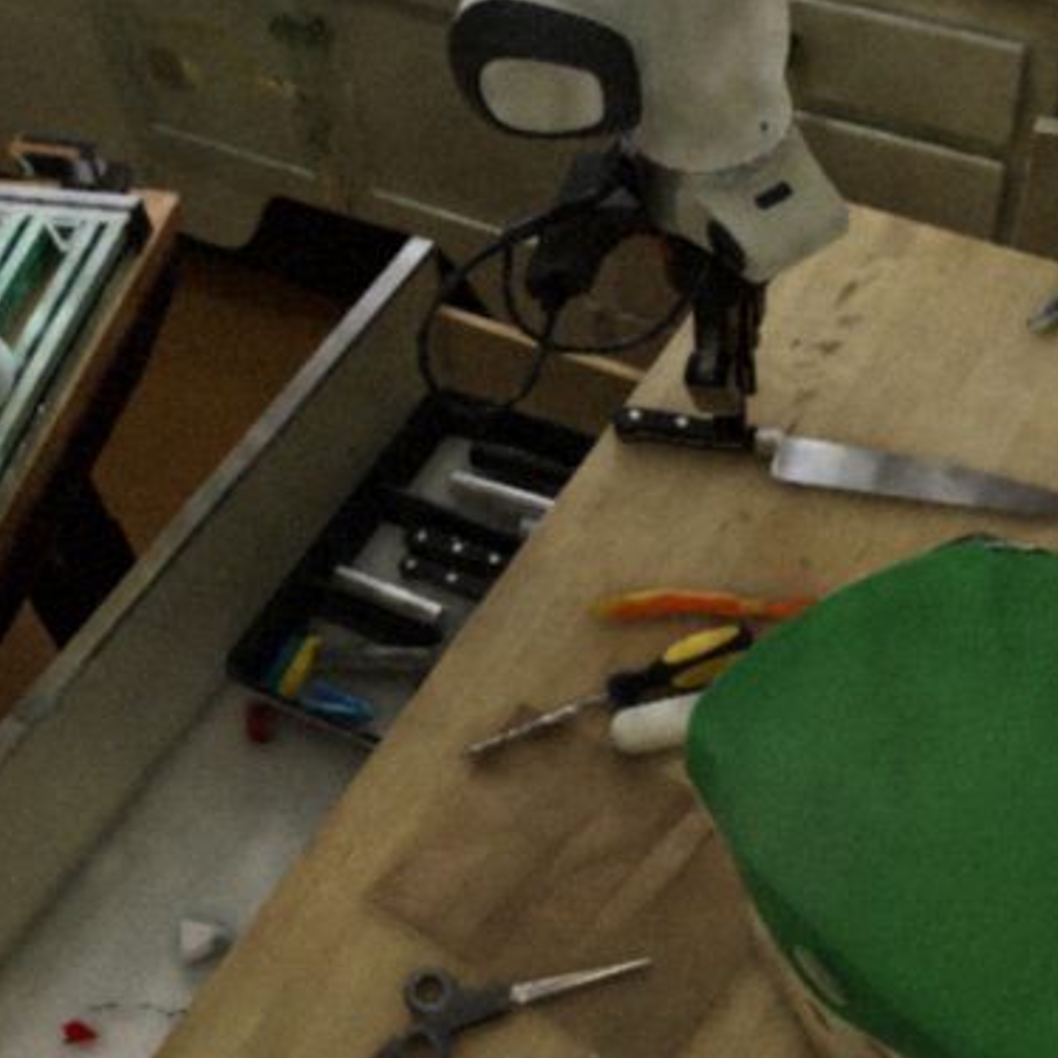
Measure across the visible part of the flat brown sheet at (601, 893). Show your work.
Real span ~ 20.7 cm
Endpoints: (449, 795), (732, 978)
Span in pixels = sqrt((732 - 449)**2 + (978 - 795)**2) = 337 px
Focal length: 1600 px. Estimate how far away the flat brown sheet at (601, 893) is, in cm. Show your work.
Depth = focal length * real span / span in pixels = 1600 * 20.7 / 337 = 98.3 cm
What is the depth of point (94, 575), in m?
1.503
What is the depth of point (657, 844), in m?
0.948
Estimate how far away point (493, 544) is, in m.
1.298
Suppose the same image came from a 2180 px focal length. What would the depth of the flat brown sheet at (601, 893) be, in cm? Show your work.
Depth = focal length * real span / span in pixels = 2180 * 20.7 / 337 = 133.9 cm
